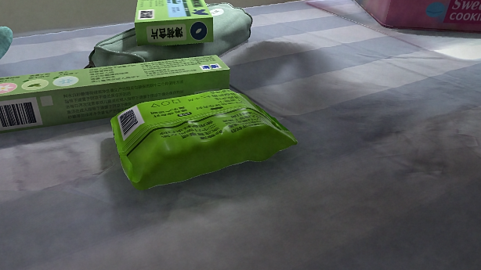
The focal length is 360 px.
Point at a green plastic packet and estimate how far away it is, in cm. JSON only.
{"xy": [147, 142], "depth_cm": 22.8}
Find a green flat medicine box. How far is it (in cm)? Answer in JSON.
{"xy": [184, 13], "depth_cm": 36.2}
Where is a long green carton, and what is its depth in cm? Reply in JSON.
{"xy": [171, 78], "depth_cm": 30.0}
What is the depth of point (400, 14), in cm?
52.4
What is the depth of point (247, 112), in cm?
25.2
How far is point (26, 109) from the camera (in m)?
0.273
